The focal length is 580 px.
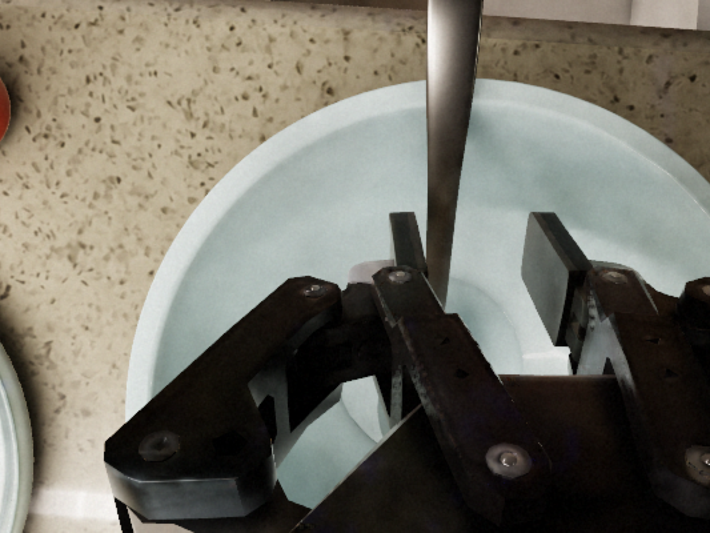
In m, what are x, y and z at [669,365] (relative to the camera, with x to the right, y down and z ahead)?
(0.049, 0.016, 0.091)

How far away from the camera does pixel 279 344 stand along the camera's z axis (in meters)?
0.10

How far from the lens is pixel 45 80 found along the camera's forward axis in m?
0.24

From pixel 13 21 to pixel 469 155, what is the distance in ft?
0.65

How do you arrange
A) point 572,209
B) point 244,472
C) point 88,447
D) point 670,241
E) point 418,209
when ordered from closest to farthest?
point 244,472
point 670,241
point 572,209
point 418,209
point 88,447

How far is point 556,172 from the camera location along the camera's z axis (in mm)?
185

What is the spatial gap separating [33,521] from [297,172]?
191mm

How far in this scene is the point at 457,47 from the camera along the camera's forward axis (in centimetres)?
15.0

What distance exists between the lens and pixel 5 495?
233 mm

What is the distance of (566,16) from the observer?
0.37 m

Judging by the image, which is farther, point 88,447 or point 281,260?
point 88,447

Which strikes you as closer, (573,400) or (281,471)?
(573,400)

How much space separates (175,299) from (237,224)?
28mm

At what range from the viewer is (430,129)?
0.530 feet

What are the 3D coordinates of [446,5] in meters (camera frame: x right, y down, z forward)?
(0.023, -0.065, 0.145)

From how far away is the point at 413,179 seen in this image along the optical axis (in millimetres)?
203

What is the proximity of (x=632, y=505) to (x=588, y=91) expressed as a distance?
20.4 centimetres

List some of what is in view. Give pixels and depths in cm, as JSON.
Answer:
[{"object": "metal spoon", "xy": [452, 67], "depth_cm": 15.2}]
